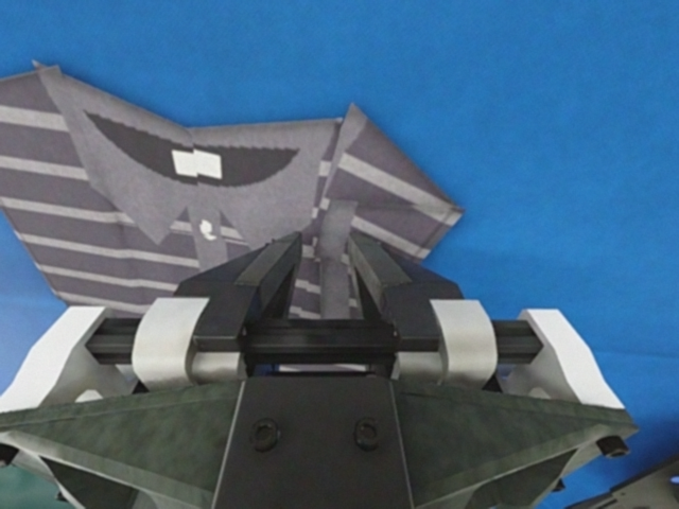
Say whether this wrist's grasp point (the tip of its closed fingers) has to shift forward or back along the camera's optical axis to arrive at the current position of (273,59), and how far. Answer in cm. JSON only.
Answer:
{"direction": "back", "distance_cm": 4.0}

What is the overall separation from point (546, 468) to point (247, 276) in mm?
92

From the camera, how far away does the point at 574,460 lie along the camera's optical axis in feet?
0.26

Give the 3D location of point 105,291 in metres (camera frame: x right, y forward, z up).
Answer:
(-0.170, 0.210, -0.027)

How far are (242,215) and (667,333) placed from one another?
0.28 m

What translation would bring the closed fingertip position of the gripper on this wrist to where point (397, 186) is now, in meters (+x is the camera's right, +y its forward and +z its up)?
(0.037, -0.019, 0.024)

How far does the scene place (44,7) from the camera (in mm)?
120

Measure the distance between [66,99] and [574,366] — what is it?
22.3cm

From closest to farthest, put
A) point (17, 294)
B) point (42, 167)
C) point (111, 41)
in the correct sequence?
point (111, 41)
point (42, 167)
point (17, 294)

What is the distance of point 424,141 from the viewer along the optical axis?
135 millimetres

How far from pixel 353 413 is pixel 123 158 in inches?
6.72

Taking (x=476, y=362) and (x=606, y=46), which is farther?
(x=606, y=46)

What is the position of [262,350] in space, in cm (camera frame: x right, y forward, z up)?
(-2.2, 8.3, -2.7)

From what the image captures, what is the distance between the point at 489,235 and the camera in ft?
0.53

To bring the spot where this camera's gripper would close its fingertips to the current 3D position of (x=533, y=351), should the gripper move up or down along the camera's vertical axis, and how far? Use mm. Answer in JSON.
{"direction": "down", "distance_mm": 39}

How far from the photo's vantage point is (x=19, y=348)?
0.29 m

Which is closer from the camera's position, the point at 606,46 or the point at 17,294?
the point at 606,46

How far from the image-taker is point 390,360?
8.7 cm

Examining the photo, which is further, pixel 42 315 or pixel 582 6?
pixel 42 315

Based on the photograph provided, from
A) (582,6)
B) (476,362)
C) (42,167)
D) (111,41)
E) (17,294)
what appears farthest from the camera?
(17,294)

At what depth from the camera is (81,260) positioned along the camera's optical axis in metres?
0.19

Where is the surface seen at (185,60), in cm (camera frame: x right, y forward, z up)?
(-6.7, 12.6, 8.4)

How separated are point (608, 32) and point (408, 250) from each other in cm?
11.3

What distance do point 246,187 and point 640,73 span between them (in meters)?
0.17

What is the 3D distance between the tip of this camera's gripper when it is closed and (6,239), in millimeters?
228

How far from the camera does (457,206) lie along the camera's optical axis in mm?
148

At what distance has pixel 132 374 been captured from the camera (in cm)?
10.1
